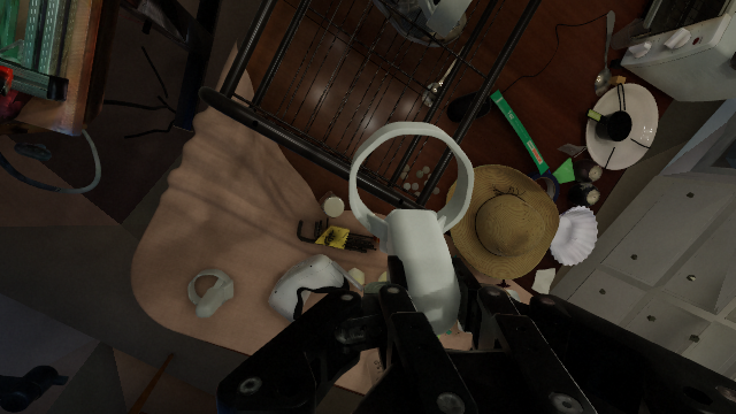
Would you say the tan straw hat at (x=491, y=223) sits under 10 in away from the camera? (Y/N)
N
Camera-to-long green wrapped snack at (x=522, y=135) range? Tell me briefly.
Estimated at 29.1 in.
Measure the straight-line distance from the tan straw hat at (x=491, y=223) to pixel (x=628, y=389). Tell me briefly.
approx 24.9 in
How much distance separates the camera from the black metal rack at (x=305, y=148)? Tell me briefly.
Maybe 11.7 in.
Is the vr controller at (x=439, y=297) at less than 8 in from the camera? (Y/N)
Y
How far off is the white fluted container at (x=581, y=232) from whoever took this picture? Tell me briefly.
Looks like 33.7 in.
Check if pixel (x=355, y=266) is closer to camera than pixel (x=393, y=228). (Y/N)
N
